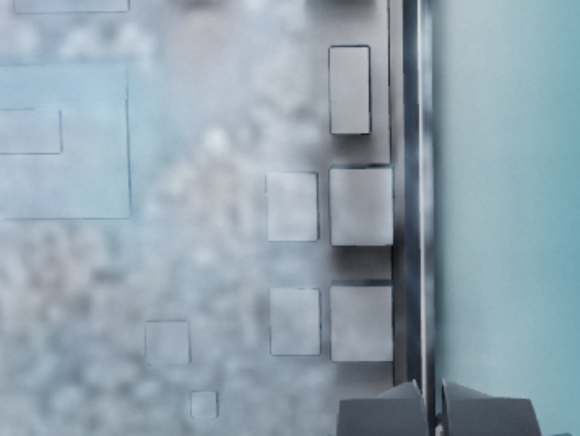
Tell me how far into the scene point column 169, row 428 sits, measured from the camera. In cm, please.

23.9 cm

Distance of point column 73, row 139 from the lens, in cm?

23.1 cm

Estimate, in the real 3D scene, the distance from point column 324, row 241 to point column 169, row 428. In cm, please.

4.4 cm

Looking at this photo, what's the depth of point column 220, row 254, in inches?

9.2 in

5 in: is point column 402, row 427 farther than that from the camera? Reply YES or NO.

YES

